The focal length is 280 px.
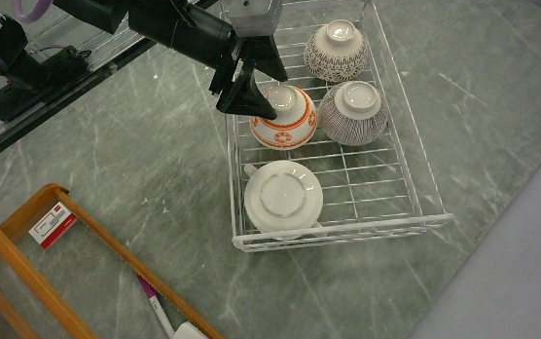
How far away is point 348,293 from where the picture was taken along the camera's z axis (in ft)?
1.373

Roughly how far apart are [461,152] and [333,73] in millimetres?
262

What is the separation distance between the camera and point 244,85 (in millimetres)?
334

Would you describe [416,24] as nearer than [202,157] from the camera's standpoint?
No

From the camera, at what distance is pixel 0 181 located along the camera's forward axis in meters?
0.517

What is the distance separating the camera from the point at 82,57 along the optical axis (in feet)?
1.929

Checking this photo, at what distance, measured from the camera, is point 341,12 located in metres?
0.619

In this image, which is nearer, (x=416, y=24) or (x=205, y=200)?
(x=205, y=200)

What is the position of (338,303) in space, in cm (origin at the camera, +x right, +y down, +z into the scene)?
(9.9, 19.7, 41.5)

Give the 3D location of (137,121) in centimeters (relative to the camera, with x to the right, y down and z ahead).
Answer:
(-26.0, -9.5, 54.7)

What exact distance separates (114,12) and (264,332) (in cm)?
44.5

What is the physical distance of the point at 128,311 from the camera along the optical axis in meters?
0.427

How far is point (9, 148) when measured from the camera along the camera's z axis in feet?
1.777

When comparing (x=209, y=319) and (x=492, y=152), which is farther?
(x=492, y=152)

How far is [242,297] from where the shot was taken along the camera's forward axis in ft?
1.394

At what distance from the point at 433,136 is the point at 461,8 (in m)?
0.332

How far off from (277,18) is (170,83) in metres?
0.377

